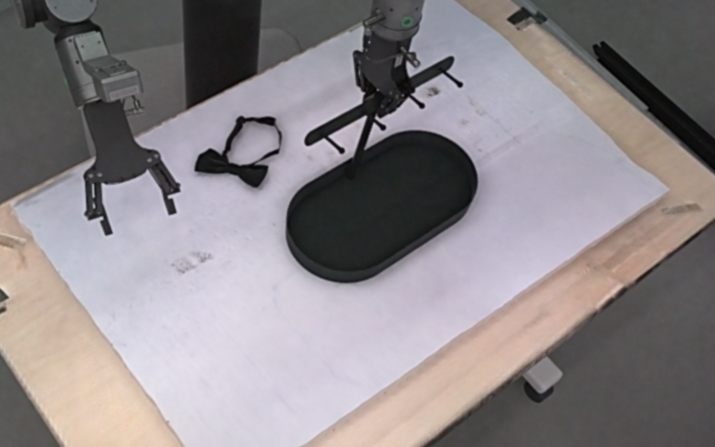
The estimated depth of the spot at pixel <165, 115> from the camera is 185.2 cm.
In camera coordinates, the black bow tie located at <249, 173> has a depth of 130.5 cm.
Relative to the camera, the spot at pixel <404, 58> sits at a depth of 111.1 cm.
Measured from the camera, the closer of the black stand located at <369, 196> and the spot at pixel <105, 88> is the spot at pixel <105, 88>.
